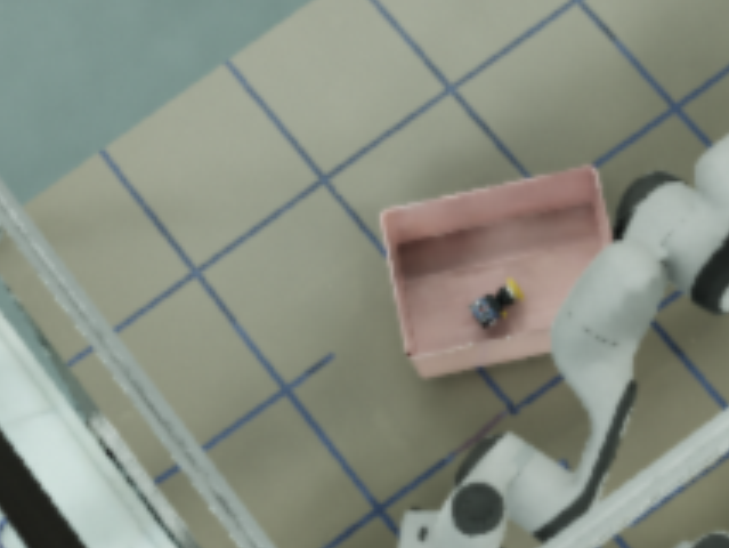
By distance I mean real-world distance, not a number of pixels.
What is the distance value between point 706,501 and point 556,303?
0.372 metres

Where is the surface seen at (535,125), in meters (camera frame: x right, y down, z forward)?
(0.256, -0.223, 4.365)

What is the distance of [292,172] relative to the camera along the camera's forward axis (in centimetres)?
438.8

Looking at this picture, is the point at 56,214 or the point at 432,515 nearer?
the point at 432,515

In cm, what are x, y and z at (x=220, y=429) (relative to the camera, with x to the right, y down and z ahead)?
(-21.0, 22.7, 423.3)

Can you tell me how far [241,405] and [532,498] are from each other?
0.611 m

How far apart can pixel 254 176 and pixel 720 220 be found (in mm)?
942

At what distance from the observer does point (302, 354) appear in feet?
13.990

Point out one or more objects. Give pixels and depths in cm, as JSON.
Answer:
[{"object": "pink bin", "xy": [542, 241], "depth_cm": 428.0}]

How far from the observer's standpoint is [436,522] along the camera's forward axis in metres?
3.879

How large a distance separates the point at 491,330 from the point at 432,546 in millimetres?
471

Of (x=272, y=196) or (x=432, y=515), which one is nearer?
(x=432, y=515)

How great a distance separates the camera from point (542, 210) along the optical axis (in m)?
4.296

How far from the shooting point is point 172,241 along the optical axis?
14.331ft

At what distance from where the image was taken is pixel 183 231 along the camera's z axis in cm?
437.3

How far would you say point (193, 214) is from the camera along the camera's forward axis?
14.378 feet

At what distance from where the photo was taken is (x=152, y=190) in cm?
440.8
